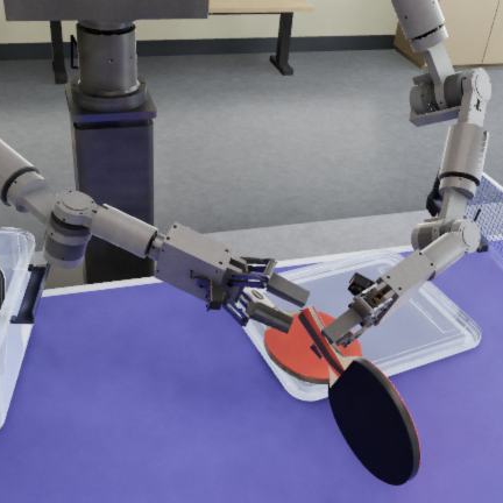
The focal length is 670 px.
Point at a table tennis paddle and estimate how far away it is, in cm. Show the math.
Location: (370, 391)
Opposite edges: (310, 305), (408, 481)
Apparent size = sqrt((408 - 310)^2 + (481 - 305)^2) = 201 px
Real size: about 26.1 cm
Depth = focal length * real size / apparent size = 670 * 26.1 / 201 = 87.0 cm
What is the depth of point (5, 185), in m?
0.984
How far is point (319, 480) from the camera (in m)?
0.937
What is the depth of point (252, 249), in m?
2.684
